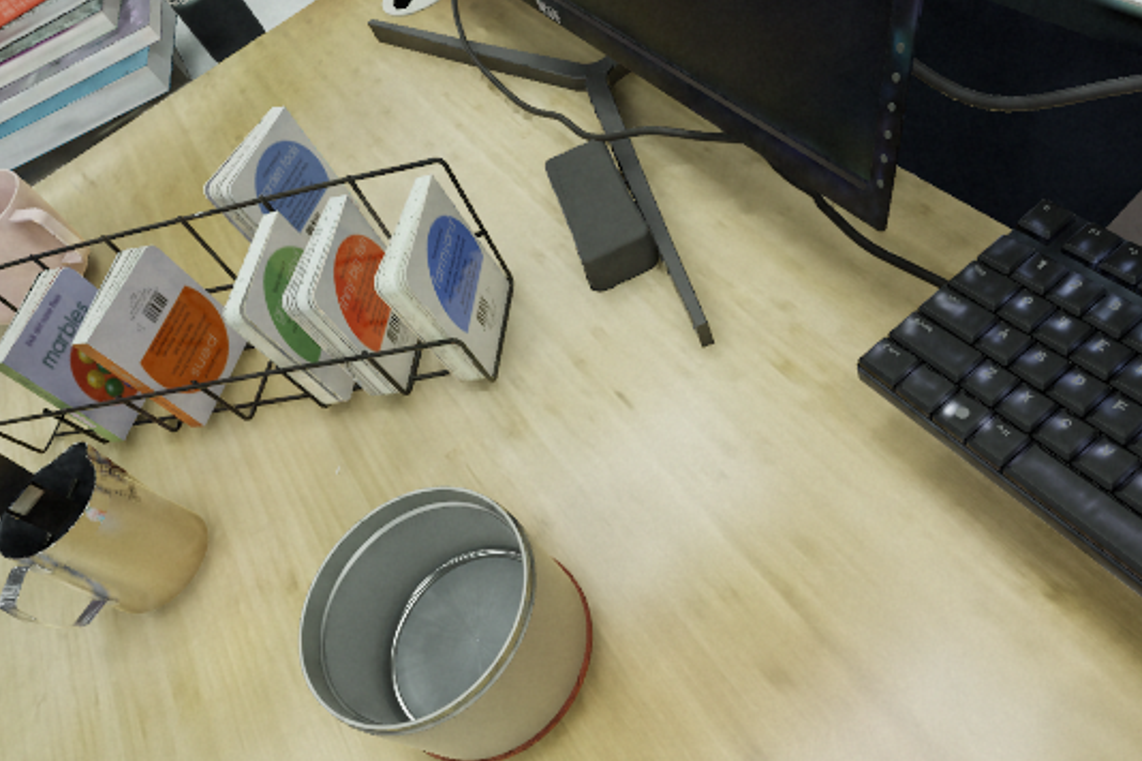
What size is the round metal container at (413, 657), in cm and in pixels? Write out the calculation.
True size ≈ 13.8 cm
Opposite edges: (343, 536), (544, 737)
Size in pixels = sqrt((544 - 343)^2 + (737 - 536)^2) = 284 px
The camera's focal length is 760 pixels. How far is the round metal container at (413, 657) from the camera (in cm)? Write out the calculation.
Depth = focal length * true size / size in pixels = 760 * 13.8 / 284 = 36.9 cm
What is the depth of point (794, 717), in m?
0.352
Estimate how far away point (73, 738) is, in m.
0.462
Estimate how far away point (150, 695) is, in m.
0.462
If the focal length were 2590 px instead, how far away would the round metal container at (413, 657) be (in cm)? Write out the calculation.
Depth = focal length * true size / size in pixels = 2590 * 13.8 / 284 = 125.9 cm
